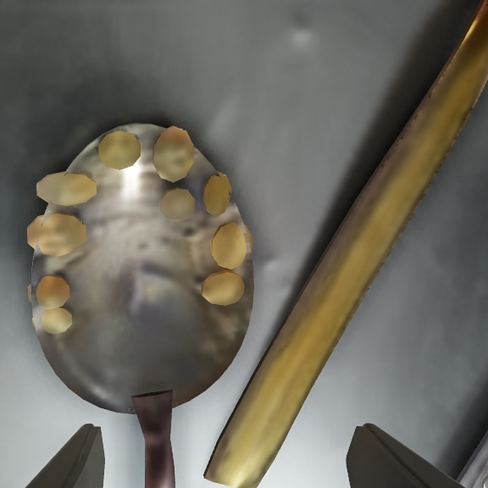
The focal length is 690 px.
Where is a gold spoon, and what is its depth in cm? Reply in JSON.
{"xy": [379, 231], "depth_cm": 15.6}
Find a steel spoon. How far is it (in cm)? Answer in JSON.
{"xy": [102, 279], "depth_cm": 14.9}
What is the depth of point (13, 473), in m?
0.165
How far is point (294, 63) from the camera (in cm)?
14.4
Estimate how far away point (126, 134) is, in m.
0.133
